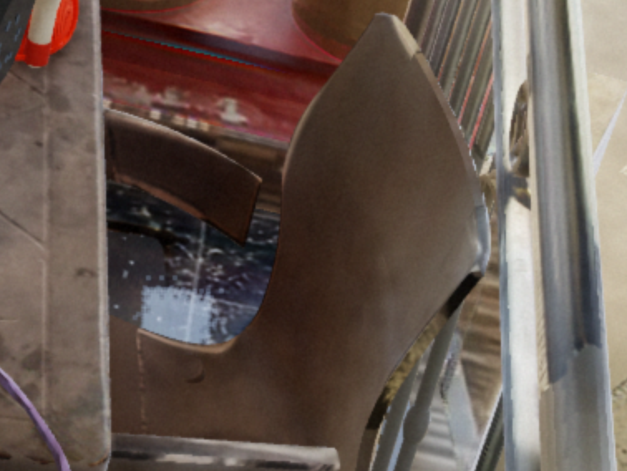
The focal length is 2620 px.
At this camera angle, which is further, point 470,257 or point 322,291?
point 322,291

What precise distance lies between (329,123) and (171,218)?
0.921m

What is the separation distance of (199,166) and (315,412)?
0.256m

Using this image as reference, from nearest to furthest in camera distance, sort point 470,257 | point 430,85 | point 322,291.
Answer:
point 470,257, point 430,85, point 322,291

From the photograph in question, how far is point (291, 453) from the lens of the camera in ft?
7.005

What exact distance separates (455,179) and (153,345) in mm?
423

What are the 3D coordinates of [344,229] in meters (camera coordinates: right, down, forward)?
(0.028, -0.005, 2.400)

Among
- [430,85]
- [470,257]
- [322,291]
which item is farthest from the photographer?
[322,291]

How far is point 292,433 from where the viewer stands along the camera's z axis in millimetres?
2444

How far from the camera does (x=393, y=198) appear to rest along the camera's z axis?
2.320m

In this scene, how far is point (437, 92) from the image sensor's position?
7.494ft

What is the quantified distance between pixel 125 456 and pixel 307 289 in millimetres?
449

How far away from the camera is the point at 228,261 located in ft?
10.703

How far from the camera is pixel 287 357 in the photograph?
8.184ft

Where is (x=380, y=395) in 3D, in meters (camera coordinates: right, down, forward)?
(0.055, 0.131, 2.142)

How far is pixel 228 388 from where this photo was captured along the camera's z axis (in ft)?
8.222

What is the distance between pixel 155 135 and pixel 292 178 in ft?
0.444

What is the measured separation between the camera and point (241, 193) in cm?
247.4

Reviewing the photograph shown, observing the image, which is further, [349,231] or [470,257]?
[349,231]

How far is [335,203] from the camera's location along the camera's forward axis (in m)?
2.411

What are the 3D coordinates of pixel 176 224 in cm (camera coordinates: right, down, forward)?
(-17.2, -1.4, 330.5)

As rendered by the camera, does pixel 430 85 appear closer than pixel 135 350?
Yes

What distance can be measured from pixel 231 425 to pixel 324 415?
10.8cm
